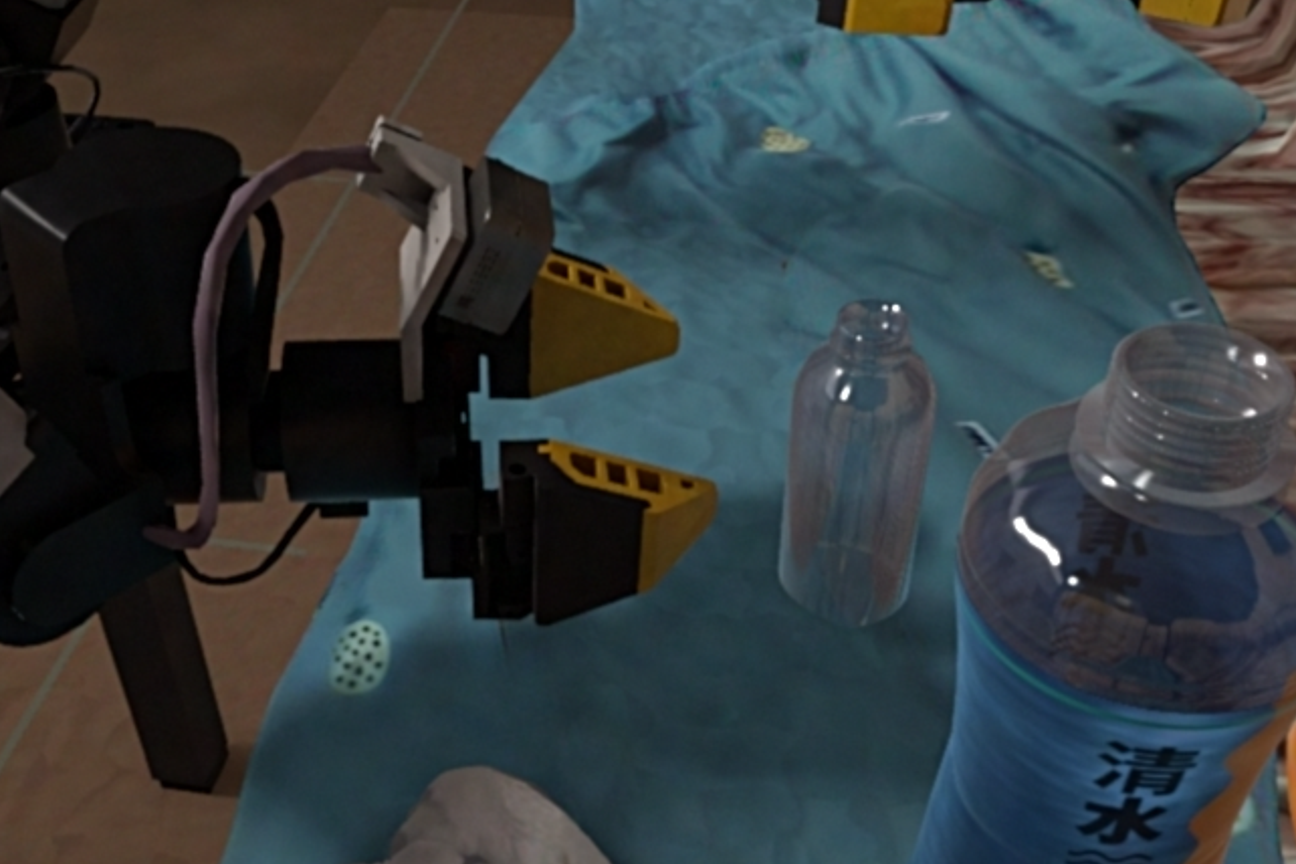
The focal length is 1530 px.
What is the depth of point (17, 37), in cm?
71.5
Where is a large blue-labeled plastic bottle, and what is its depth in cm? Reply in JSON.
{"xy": [1171, 606], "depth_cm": 32.2}
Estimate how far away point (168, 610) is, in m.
1.002
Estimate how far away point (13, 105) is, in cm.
73.9
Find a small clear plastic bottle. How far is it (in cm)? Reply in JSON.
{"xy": [836, 473], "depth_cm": 54.8}
